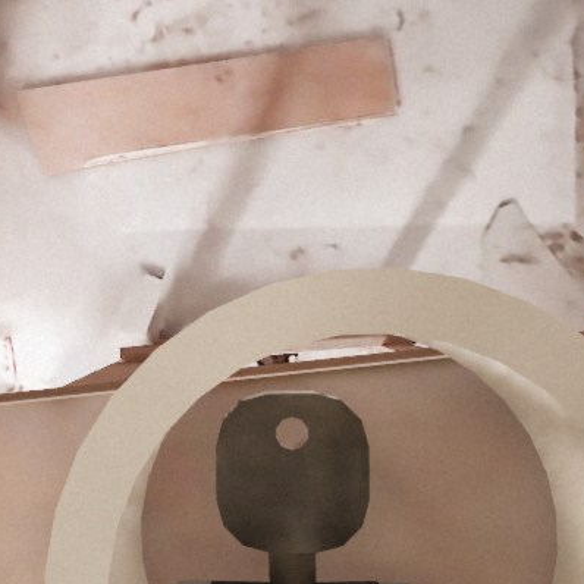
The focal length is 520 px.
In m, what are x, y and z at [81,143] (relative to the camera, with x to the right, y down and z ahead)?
(-0.489, -0.343, 1.156)

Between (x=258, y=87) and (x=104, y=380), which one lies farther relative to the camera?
(x=258, y=87)

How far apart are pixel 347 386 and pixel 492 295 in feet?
0.102

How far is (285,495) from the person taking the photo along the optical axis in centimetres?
7.7

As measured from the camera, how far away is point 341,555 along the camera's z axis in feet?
0.302

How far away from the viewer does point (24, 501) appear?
88mm

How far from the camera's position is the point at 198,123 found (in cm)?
118.2

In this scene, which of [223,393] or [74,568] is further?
[223,393]

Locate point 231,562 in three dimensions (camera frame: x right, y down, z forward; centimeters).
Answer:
(-1.1, 4.9, 9.0)

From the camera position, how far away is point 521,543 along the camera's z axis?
9.5cm

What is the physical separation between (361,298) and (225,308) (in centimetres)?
1.9

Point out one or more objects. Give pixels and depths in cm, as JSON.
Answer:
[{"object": "pinkish-brown plank", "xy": [283, 97], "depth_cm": 120.1}, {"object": "small key", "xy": [283, 504], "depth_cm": 7.7}]

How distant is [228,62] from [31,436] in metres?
1.239

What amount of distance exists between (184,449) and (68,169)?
1.212 m

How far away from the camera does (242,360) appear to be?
2.77 inches

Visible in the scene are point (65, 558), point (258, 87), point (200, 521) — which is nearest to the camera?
point (65, 558)

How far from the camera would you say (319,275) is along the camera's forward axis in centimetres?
7.2

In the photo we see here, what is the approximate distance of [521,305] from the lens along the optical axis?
7.4 cm
